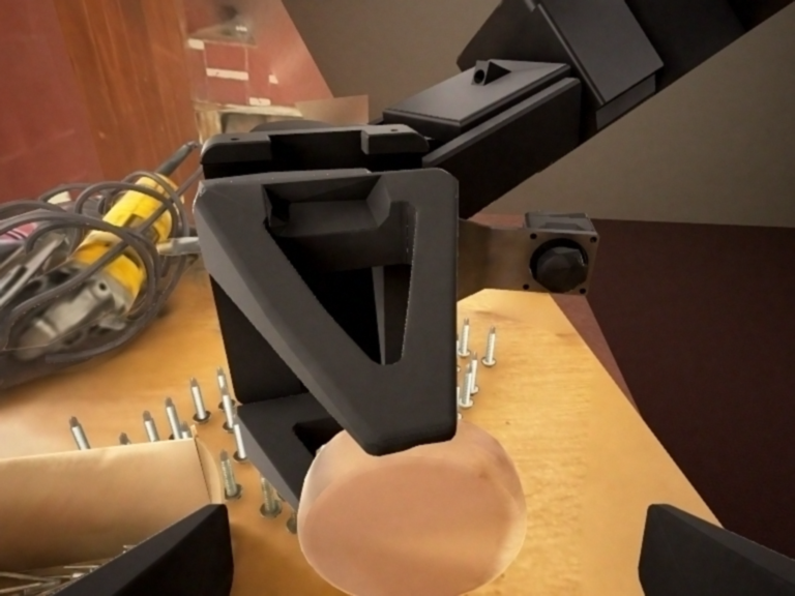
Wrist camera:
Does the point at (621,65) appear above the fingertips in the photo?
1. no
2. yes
2
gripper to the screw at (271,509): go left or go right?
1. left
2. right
1
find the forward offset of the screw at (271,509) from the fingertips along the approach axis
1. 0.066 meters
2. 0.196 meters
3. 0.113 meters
2
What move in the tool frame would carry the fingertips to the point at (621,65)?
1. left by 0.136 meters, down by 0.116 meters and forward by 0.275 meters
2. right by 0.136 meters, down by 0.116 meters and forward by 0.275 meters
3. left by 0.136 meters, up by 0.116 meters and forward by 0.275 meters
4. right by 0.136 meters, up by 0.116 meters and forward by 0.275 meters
4
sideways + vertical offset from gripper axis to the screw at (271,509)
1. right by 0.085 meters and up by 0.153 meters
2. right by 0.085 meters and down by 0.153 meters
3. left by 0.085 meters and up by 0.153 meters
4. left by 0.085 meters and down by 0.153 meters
4
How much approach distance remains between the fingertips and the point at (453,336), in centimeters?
2.2 centimeters
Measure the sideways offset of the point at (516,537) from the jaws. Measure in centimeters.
Right by 1.4 centimeters
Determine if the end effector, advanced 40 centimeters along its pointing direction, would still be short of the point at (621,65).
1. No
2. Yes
1
